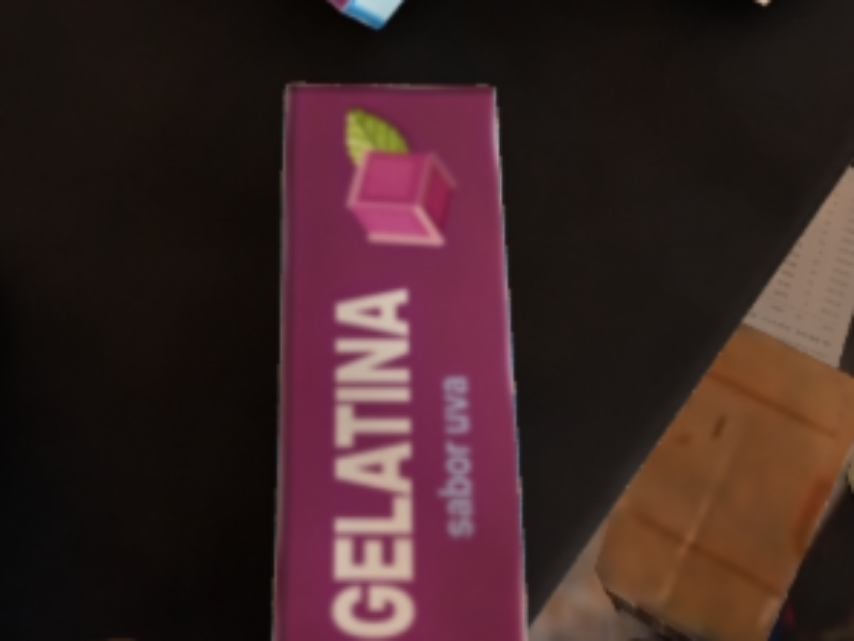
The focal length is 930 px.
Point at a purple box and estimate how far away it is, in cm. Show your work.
Location: (396, 639)
Endpoints: (276, 498), (522, 498)
Apparent size = 522 - 276 = 246 px
Physical size ≈ 2.6 cm
Depth = focal length · physical size / apparent size = 930 · 2.6 / 246 = 9.8 cm
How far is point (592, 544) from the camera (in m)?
0.427
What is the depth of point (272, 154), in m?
0.212
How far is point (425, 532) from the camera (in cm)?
9.7
